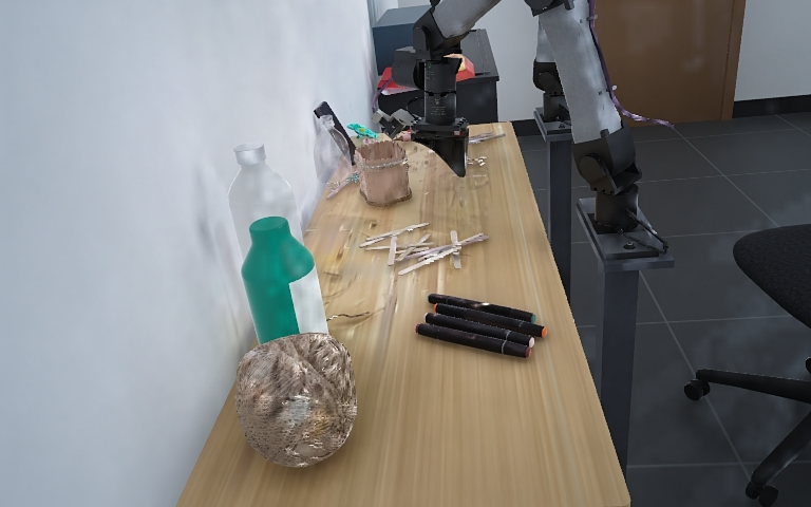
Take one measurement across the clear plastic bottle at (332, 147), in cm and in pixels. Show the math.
Real span ~ 7.4 cm
Opposite edges: (313, 151), (348, 145)
Apparent span = sqrt((348 - 313)**2 + (151 - 145)**2) = 36 px
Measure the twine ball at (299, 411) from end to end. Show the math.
Real span ~ 12.2 cm
Opposite edges: (284, 337), (310, 465)
Apparent span = sqrt((310 - 284)**2 + (465 - 337)**2) = 131 px
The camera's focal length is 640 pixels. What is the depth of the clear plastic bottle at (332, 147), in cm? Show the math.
Distance from the camera = focal length * real span / apparent span = 640 * 7.4 / 36 = 131.6 cm
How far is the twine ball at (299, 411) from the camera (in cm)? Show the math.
Distance from the camera = focal length * real span / apparent span = 640 * 12.2 / 131 = 59.6 cm
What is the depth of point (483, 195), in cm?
118.9
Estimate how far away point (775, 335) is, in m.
1.91
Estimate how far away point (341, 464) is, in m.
0.62
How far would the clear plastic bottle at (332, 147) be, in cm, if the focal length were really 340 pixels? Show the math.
Distance from the camera = focal length * real span / apparent span = 340 * 7.4 / 36 = 69.9 cm
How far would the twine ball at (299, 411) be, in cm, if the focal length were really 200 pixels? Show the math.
Distance from the camera = focal length * real span / apparent span = 200 * 12.2 / 131 = 18.6 cm
